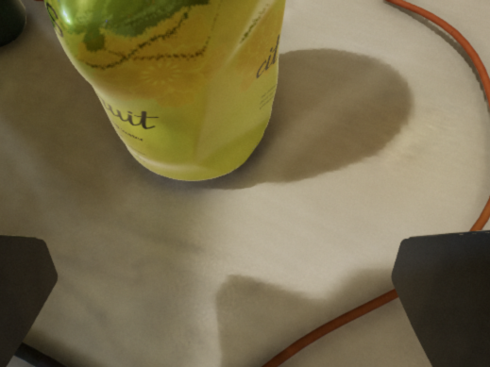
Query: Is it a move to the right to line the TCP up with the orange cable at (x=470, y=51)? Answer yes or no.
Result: Yes
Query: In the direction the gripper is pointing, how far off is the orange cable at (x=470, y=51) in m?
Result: The orange cable at (x=470, y=51) lies ahead of the gripper tips, along the gripper axis, by 0.128 m.
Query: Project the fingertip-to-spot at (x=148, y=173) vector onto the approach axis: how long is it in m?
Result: The gripper's remaining advance to be level with the spot at (x=148, y=173) is 0.081 m.
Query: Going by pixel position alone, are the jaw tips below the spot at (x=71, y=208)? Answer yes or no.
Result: Yes.
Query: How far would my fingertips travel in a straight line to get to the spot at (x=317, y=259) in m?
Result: The gap between the jaw tips and the spot at (x=317, y=259) is about 0.073 m.
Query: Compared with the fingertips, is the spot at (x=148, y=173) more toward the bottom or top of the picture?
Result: The spot at (x=148, y=173) is nearer the top of the picture than the fingertips.
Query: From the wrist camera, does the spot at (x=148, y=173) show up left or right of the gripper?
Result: In the photo, the spot at (x=148, y=173) is found to the left of the gripper.
